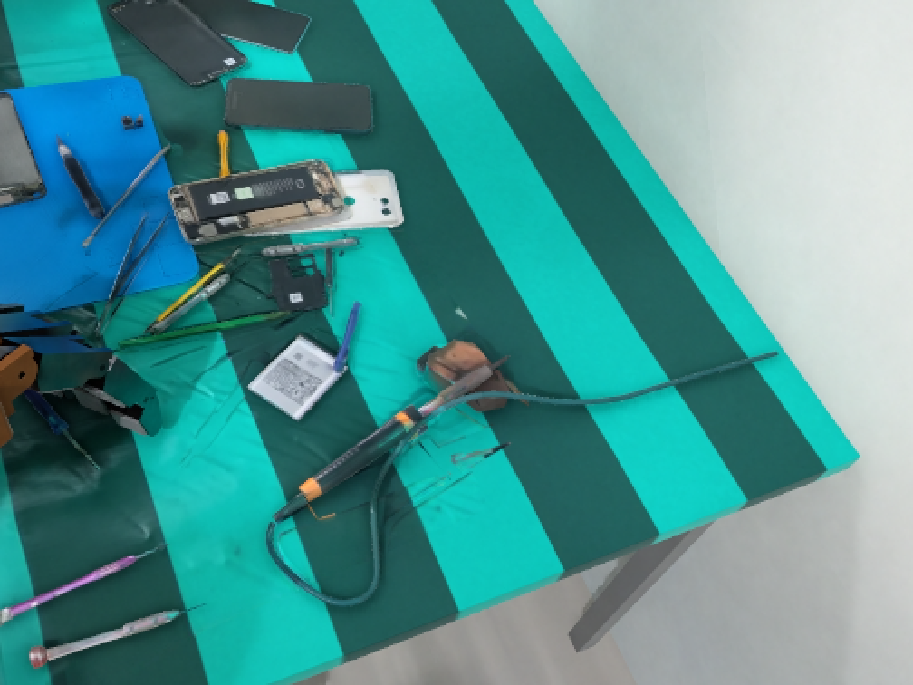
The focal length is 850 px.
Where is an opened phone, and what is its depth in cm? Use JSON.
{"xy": [267, 200], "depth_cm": 81.3}
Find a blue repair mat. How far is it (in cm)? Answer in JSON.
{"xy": [31, 260], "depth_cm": 74.2}
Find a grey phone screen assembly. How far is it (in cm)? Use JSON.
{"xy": [17, 192], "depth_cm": 77.5}
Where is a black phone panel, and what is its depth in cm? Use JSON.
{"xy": [171, 26], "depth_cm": 93.9}
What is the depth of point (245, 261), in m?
0.777
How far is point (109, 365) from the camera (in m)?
0.576
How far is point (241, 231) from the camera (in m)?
0.787
